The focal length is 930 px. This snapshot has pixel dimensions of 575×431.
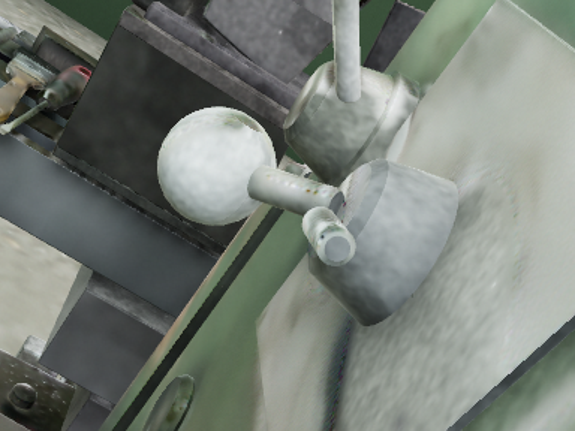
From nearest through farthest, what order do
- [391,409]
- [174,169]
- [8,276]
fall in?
[391,409], [174,169], [8,276]

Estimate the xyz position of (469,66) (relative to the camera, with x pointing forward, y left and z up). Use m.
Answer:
(0.316, -0.062, 0.051)

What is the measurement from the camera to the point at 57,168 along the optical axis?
26.81 inches

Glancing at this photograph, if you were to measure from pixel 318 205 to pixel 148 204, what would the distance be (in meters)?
0.430

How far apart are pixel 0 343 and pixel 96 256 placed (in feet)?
5.359

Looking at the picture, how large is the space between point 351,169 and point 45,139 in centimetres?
39.6

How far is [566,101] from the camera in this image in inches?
9.20

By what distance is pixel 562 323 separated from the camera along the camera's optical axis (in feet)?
0.592

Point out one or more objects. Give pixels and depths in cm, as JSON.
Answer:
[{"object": "red handled screwdriver", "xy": [47, 101], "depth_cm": 71.8}, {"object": "wooden handled paint brush", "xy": [26, 75], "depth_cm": 74.2}]

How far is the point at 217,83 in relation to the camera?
0.648 meters

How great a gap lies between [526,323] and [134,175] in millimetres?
510

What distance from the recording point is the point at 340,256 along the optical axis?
231 millimetres

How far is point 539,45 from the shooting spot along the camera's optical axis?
270mm

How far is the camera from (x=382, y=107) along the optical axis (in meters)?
0.352

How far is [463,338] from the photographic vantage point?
0.696 feet

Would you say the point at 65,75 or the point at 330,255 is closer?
the point at 330,255

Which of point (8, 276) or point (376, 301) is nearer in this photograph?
point (376, 301)

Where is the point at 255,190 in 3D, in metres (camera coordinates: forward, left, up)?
(0.275, 0.010, 0.007)
